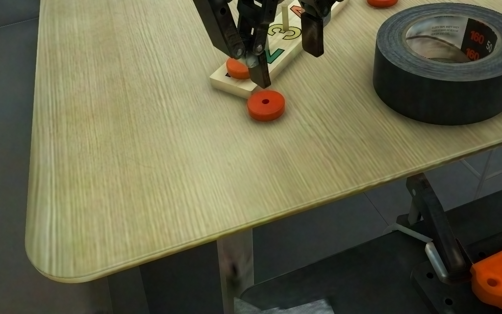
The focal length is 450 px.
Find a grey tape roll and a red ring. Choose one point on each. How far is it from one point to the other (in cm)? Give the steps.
Grey tape roll: at (448, 97), depth ≈ 37.2 cm
Red ring: at (258, 111), depth ≈ 42.1 cm
Gap in the image plane ≈ 15.6 cm
Depth gap = 42.1 - 37.2 = 4.9 cm
Straight-line distance = √(gap in the image plane² + depth gap²) = √(15.6² + 4.9²) = 16.4 cm
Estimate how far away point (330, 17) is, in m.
0.388
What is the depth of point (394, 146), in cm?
38.4
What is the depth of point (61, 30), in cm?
59.9
